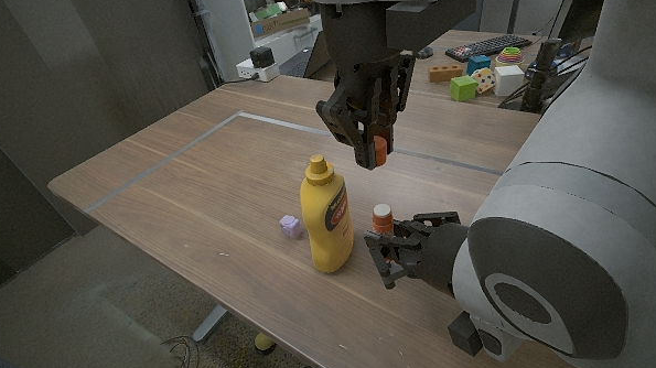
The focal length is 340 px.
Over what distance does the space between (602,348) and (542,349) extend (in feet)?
0.91

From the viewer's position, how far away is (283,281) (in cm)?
53.9

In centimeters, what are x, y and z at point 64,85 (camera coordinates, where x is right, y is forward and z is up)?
(-133.2, 174.6, 50.0)

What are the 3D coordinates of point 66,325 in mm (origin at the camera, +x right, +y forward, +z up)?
(-1179, 1565, -639)

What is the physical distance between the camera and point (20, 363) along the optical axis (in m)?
1.46

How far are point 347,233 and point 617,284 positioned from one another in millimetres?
391

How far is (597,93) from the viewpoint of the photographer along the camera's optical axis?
0.20m

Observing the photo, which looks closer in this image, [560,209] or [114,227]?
[560,209]

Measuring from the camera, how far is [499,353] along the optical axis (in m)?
0.32

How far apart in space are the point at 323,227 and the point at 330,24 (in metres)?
0.27

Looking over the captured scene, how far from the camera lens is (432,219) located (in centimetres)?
43.2

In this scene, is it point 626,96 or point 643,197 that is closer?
point 643,197

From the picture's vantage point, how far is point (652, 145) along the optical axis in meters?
0.18

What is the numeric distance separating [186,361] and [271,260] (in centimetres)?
107.4

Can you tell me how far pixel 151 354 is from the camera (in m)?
1.40

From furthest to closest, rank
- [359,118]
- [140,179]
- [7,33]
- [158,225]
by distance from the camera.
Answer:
1. [7,33]
2. [140,179]
3. [158,225]
4. [359,118]

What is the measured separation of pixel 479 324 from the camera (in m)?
0.31
